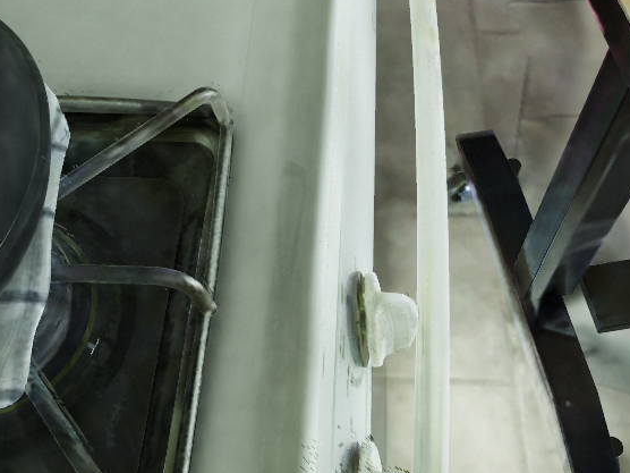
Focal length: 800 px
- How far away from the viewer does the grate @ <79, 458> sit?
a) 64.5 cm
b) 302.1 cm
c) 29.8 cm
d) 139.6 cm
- c)
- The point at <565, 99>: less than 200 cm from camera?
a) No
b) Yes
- b)
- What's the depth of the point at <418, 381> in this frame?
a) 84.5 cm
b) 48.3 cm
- b)
